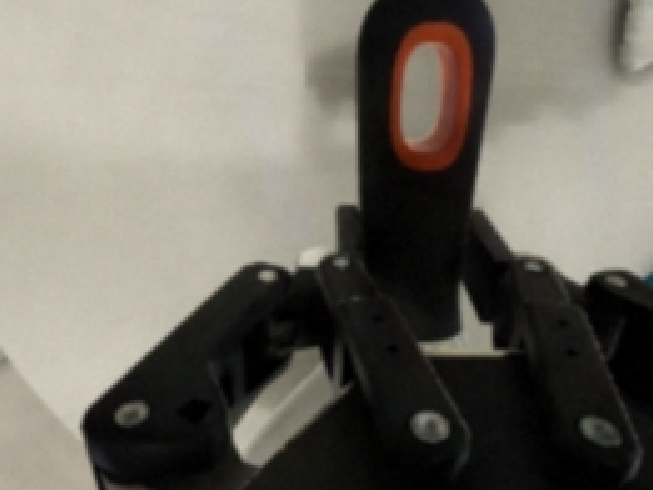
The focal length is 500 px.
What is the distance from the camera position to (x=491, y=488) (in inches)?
2.83

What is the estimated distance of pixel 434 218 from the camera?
14.1 cm

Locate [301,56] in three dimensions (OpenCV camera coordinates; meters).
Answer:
(-0.010, -0.071, 0.189)

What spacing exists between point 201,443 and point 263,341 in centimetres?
4.7

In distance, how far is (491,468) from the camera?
7.5 centimetres

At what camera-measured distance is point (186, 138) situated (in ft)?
0.665

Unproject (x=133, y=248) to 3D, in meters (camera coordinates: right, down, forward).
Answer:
(-0.088, 0.002, 0.225)

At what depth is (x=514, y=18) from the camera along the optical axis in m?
0.185

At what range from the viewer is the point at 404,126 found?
20.3 cm

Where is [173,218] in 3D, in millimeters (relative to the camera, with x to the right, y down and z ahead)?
(-68, -11, 219)

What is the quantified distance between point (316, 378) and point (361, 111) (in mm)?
94

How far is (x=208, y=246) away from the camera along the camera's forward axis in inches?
8.88

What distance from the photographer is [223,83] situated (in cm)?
19.3

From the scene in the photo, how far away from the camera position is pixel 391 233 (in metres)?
0.144
